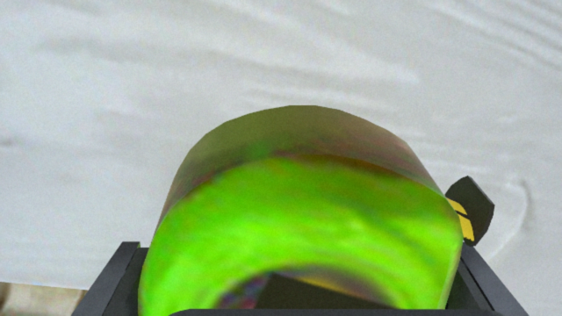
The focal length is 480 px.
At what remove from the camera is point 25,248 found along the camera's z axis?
5.86 inches

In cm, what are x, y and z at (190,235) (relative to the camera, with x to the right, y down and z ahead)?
(-1.6, 1.4, 8.5)

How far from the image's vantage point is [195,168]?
9.4 cm

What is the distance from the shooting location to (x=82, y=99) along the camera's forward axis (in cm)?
13.8

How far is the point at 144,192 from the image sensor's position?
153mm

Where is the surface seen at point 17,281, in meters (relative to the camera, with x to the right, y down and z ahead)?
(-0.084, 0.039, 0.152)

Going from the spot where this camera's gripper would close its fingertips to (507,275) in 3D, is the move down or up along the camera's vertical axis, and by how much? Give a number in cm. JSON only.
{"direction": "down", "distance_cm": 2.5}

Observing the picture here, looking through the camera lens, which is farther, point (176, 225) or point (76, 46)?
point (76, 46)

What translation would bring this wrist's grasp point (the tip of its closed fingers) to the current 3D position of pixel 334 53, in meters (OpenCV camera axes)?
(0.014, -0.061, 0.042)

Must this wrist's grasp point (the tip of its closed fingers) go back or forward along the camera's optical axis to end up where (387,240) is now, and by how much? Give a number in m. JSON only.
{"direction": "back", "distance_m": 0.026}

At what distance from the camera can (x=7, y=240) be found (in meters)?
0.15

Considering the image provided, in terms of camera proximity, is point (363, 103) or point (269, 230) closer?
point (269, 230)

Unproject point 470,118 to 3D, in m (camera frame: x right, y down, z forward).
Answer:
(0.071, -0.015, 0.178)

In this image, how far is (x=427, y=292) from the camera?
0.304 feet

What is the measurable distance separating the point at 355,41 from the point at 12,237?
0.12 meters

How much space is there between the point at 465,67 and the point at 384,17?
38 mm

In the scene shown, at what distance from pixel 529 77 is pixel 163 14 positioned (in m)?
0.13

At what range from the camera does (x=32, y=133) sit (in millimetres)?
138

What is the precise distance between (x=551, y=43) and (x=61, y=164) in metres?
0.17

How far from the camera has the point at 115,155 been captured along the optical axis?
5.77 inches

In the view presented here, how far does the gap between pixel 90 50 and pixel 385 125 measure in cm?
9.9

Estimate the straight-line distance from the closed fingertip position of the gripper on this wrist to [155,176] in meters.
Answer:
0.06

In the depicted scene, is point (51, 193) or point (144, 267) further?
point (51, 193)

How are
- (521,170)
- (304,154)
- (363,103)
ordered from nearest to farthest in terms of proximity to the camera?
(304,154) → (363,103) → (521,170)

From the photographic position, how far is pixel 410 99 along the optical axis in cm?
16.8

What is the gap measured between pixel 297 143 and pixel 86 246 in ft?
0.32

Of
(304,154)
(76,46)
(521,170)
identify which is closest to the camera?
(304,154)
